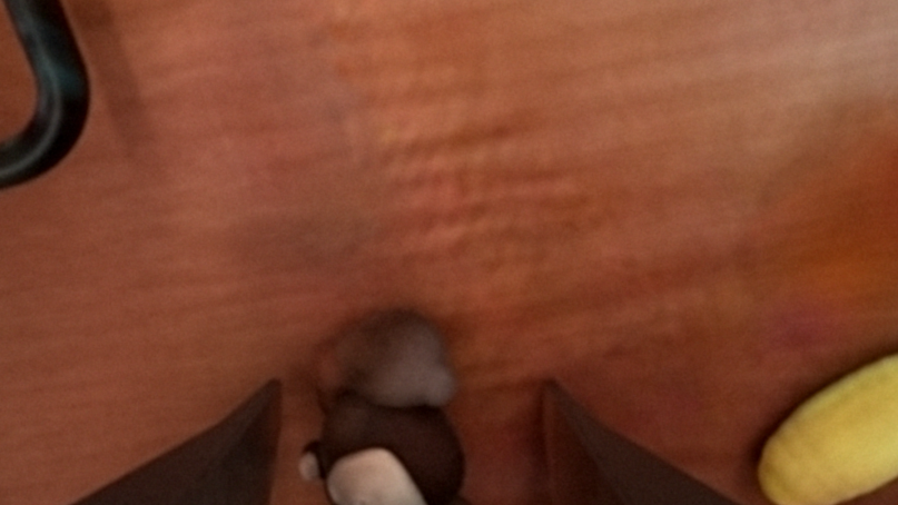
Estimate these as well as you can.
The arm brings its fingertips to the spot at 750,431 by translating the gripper 8.6 cm right, 1.1 cm down and 0.9 cm forward.
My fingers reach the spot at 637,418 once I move 5.7 cm right, 0.7 cm down and 0.8 cm forward.
